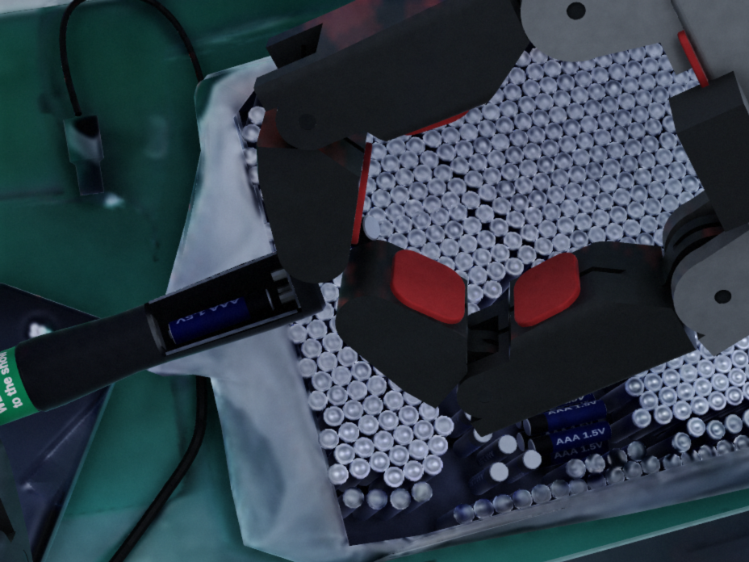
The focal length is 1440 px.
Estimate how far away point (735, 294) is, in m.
0.506
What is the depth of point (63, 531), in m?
0.694
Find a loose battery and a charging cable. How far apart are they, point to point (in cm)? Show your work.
Loose battery: at (584, 408), depth ≈ 74.5 cm
Charging cable: at (87, 161), depth ≈ 72.1 cm
Gap across the image ≈ 28.1 cm
Depth gap = 74.5 - 72.1 = 2.4 cm
Total distance = √(gap across the image² + depth gap²) = √(28.1² + 2.4²) = 28.2 cm
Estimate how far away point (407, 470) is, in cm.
69.0
